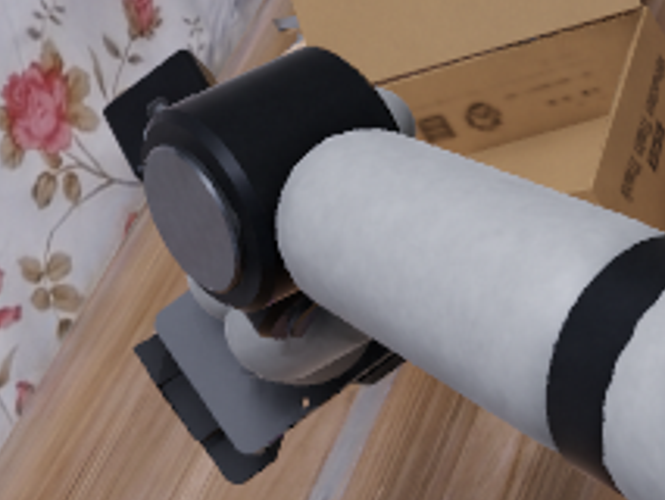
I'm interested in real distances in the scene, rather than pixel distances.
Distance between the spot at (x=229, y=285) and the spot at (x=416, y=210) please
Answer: ~84 mm.
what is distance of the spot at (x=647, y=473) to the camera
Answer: ~462 mm.
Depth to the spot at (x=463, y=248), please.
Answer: ~518 mm.
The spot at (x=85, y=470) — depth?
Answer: ~1166 mm.
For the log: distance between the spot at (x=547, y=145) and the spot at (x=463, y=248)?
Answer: ~632 mm.
